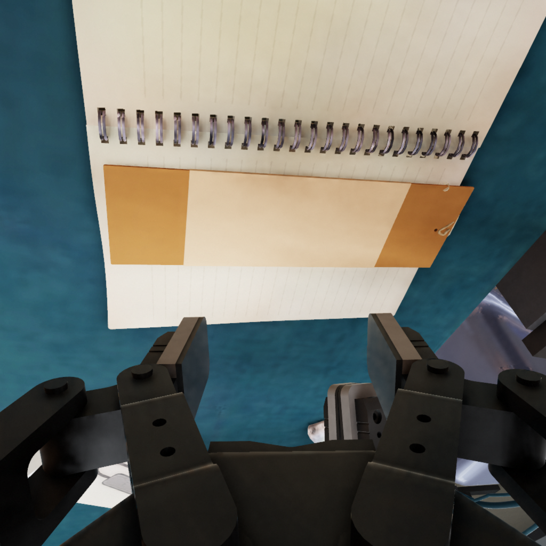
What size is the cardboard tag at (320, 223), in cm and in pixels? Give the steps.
True span ~ 21.3 cm
Opposite edges: (107, 214), (452, 230)
Span in pixels = sqrt((452 - 107)**2 + (230 - 214)**2) = 345 px
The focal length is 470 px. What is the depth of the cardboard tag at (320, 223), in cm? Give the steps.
Distance from the camera = focal length * true span / span in pixels = 470 * 21.3 / 345 = 29.0 cm
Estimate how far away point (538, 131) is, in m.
0.273
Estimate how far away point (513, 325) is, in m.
0.602
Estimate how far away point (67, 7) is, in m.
0.189
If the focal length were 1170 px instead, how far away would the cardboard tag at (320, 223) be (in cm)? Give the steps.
Distance from the camera = focal length * true span / span in pixels = 1170 * 21.3 / 345 = 72.2 cm
